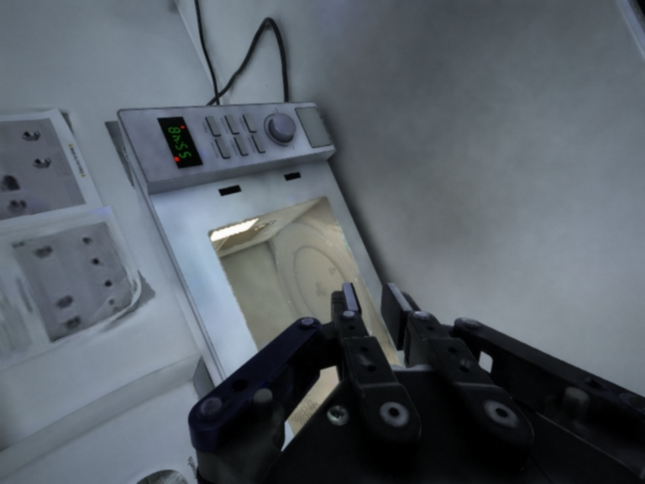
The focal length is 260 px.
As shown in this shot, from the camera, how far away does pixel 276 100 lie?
0.470 meters

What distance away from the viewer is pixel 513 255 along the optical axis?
254 mm

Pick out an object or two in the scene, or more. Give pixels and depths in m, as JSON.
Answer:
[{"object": "black power cord", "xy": [263, 25], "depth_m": 0.419}]

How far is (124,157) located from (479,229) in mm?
622

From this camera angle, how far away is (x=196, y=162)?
0.272 metres

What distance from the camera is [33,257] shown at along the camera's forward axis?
41.8cm

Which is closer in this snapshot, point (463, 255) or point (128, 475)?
point (463, 255)

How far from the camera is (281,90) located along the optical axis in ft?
1.474

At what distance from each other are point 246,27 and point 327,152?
0.311 meters

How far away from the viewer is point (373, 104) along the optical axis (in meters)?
0.320

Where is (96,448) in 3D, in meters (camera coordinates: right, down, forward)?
(-0.271, 0.247, 0.314)

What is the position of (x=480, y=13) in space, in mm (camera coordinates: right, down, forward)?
(129, -187, 214)

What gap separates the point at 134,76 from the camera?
566 mm

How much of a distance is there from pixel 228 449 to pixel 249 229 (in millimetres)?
334

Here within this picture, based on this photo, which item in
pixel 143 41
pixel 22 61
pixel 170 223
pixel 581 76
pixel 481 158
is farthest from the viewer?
pixel 143 41

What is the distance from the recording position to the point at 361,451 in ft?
0.202

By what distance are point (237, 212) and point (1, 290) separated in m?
0.404

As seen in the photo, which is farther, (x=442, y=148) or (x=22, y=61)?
(x=22, y=61)
